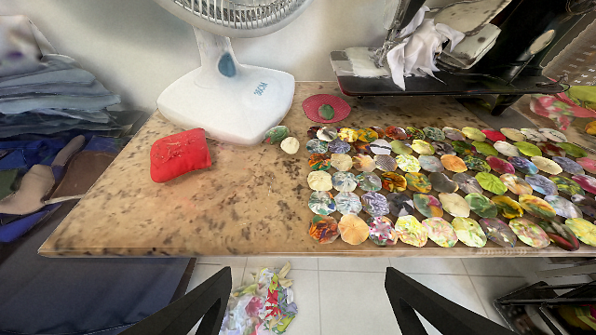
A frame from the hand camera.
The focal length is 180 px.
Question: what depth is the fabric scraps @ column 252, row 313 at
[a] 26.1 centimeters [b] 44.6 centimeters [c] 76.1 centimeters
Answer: c

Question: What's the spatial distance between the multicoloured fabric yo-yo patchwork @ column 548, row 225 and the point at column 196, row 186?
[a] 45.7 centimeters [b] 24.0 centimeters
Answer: a

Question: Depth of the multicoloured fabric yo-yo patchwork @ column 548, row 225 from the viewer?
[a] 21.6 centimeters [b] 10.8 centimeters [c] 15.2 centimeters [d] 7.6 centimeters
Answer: a

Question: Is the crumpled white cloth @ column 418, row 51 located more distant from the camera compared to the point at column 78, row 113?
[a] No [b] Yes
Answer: a

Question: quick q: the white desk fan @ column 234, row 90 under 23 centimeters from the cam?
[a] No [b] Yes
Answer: a

